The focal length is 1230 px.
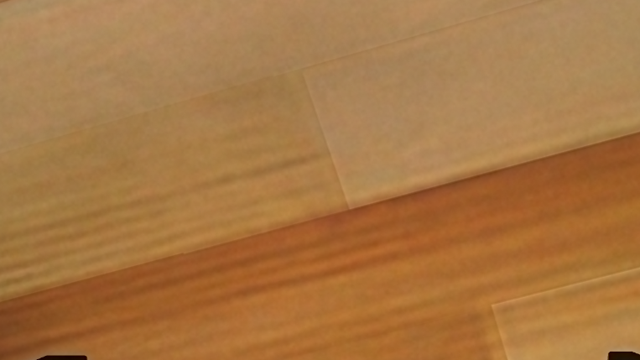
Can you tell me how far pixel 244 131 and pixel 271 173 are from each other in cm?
1.0

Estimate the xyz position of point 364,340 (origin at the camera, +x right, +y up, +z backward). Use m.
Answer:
(0.009, -0.034, -0.260)

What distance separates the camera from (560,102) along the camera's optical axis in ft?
0.771

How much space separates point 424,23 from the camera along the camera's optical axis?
22.9 cm

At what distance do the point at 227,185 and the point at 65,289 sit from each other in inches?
1.66

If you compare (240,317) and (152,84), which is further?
(240,317)

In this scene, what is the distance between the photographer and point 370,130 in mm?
239

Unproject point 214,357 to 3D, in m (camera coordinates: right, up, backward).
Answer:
(-0.022, -0.038, -0.263)

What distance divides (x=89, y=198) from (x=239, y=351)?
46mm

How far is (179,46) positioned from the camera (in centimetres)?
23.2

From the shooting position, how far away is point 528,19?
0.228 meters

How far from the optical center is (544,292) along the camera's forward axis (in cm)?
25.3

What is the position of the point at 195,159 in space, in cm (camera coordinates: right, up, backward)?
(-2.4, 0.4, -24.2)

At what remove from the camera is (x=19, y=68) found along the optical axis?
23.5 cm

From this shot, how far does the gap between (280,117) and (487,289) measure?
57 mm

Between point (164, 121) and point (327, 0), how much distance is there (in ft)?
0.131

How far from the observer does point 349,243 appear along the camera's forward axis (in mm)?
250

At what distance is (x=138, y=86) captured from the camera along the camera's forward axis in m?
0.236

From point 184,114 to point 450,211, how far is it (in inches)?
2.21
